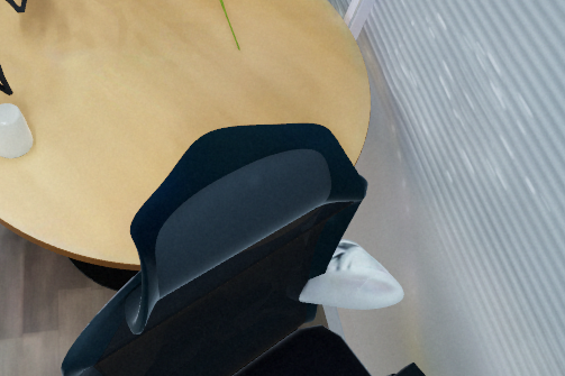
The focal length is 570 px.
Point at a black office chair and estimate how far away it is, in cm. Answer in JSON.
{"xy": [155, 351], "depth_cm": 89.1}
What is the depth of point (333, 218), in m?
0.98
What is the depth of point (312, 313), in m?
1.12
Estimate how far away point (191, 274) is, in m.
0.70
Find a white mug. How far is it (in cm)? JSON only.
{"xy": [16, 135], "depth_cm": 107.3}
